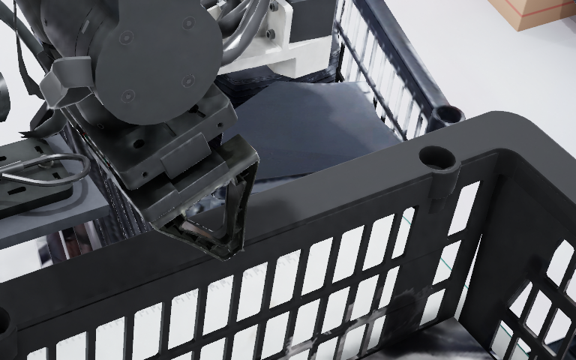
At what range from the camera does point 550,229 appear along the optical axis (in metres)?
0.818

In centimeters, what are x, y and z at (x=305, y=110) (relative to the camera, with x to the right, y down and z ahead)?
(1.8, -7.1, 128.2)

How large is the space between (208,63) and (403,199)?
306 millimetres

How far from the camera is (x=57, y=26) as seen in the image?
512 mm

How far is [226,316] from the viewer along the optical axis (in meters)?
0.935

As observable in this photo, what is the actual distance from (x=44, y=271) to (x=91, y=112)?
12.6 cm

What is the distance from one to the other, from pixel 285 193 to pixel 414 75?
48.7 centimetres

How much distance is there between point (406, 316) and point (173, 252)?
0.805 ft

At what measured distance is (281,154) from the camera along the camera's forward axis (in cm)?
122.9

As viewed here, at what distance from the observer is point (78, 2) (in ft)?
1.642

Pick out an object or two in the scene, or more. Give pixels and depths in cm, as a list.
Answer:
- black crate (533,189): 81.8 cm

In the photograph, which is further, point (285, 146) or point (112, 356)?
point (285, 146)

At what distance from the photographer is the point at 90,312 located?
2.246 feet

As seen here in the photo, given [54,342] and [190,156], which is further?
[54,342]

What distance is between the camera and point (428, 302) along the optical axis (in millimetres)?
971

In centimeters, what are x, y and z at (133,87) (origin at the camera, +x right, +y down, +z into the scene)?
(-6.2, -3.7, 49.9)

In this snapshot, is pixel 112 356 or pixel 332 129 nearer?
pixel 112 356

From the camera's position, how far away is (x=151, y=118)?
0.513m
